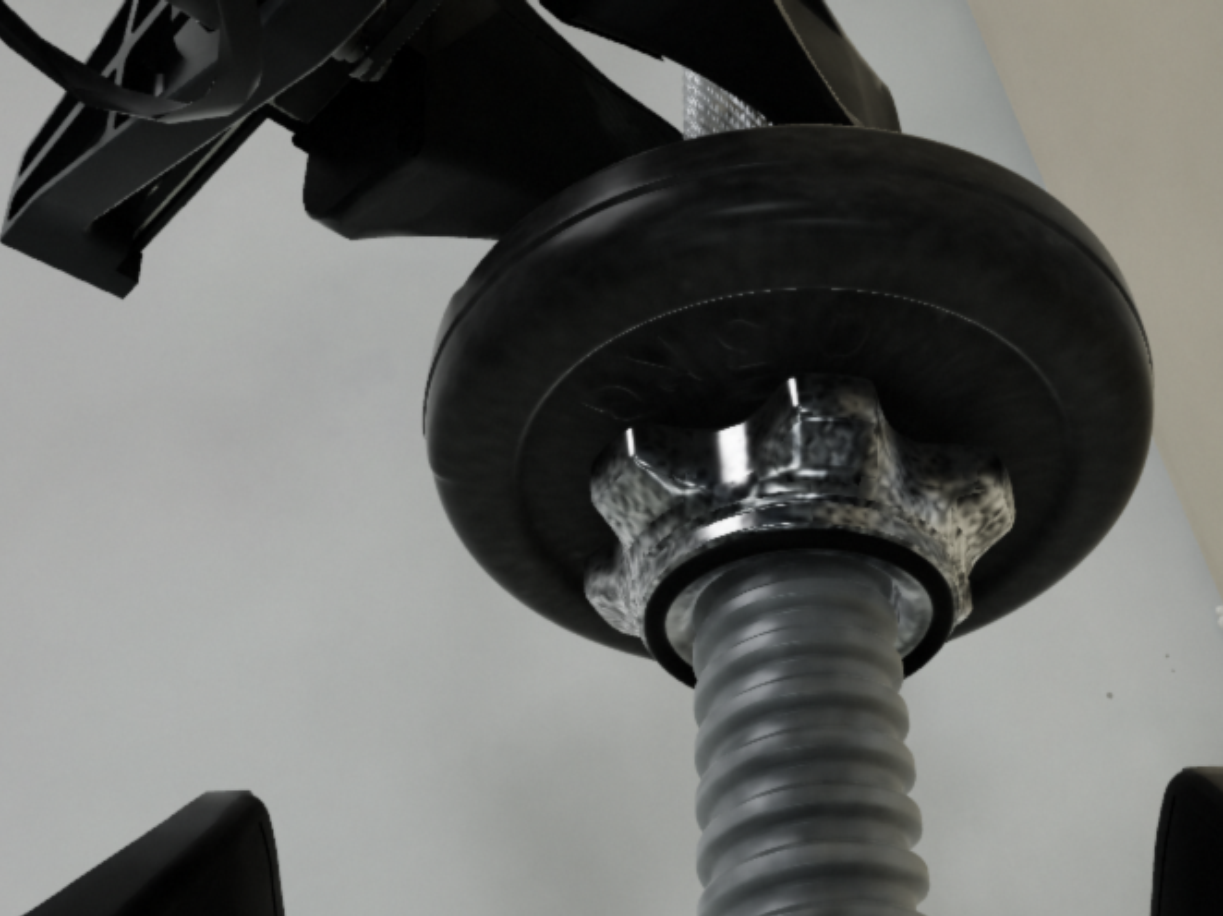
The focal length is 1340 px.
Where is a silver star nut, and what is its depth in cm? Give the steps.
Location: (747, 471)
Edge pixels: (615, 536), (1013, 519)
Span in pixels = √((1013 - 615)² + (536 - 519)²) = 398 px
Actual span ≈ 4.7 cm
Depth = focal length · actual span / span in pixels = 1340 · 4.7 / 398 = 15.8 cm
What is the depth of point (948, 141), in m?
0.618
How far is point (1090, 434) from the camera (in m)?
0.164
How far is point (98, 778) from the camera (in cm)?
53.8
